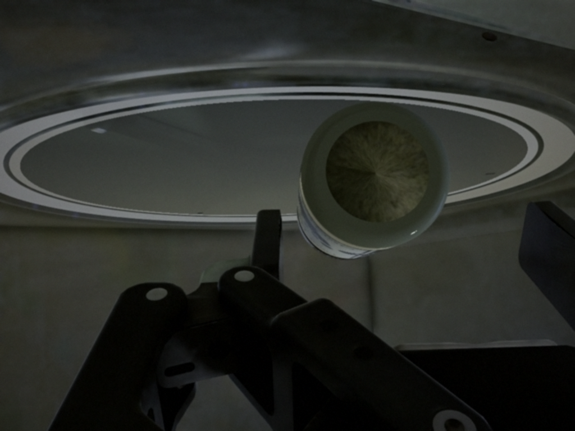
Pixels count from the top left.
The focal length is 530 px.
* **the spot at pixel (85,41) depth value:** 11.0 cm
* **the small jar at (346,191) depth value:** 15.2 cm
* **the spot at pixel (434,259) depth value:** 41.5 cm
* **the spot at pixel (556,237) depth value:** 13.9 cm
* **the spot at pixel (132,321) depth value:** 10.1 cm
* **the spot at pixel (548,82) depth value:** 15.1 cm
